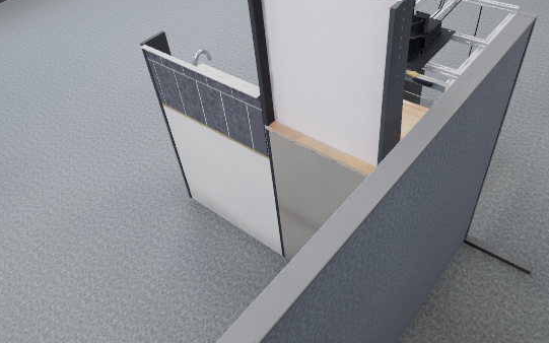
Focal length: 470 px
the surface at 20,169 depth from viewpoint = 2.12 m
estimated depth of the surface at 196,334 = 1.49 m
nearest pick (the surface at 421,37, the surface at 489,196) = The surface at 421,37
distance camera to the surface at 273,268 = 1.63 m
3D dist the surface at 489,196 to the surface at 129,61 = 2.03 m
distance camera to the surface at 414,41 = 1.34 m
